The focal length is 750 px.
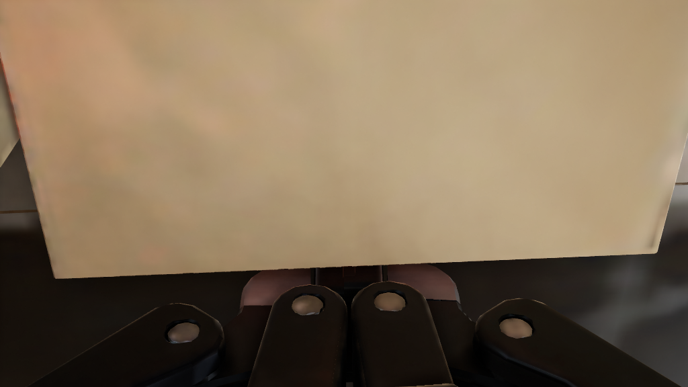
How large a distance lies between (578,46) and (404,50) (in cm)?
2.5

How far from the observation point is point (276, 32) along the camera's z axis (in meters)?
0.101

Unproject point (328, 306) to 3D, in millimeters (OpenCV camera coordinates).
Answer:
(-2, 17, 113)

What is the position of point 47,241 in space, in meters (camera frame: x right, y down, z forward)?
(-0.046, 0.007, 0.116)

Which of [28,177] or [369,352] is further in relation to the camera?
[28,177]

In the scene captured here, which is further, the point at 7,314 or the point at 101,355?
the point at 7,314

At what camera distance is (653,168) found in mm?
117

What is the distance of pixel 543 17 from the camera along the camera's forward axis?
103 millimetres

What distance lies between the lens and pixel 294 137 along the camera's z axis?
11.0 centimetres

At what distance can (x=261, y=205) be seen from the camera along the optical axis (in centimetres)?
11.5

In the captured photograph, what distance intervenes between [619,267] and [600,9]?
86 mm

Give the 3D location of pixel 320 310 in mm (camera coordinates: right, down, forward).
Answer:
(-4, 18, 113)

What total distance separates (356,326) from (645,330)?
0.340 ft

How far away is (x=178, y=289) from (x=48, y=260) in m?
0.028

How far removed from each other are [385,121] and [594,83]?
3.1 centimetres

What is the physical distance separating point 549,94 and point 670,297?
0.093 meters

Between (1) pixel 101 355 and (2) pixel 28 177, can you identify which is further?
(2) pixel 28 177

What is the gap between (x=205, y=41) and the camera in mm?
101

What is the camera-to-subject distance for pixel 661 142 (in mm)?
115

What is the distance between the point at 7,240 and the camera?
0.156m

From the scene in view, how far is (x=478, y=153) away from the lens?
0.113 meters
